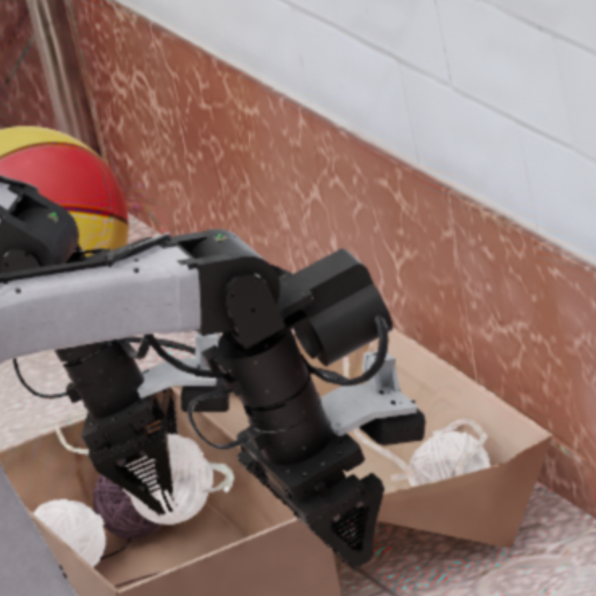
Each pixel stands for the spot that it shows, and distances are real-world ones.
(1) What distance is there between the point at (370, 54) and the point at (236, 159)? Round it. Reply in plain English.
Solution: Around 0.4m.
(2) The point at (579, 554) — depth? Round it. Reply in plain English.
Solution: About 3.6m from the camera.
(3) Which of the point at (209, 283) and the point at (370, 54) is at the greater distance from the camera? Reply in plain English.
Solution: The point at (370, 54).
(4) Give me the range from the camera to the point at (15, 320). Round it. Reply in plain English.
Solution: 3.1m.
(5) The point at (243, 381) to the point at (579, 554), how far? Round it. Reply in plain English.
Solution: Around 0.5m.
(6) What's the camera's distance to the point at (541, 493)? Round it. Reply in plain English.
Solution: The point at (541, 493) sits about 3.7m away.
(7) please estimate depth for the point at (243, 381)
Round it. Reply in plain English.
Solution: 3.2m or so.
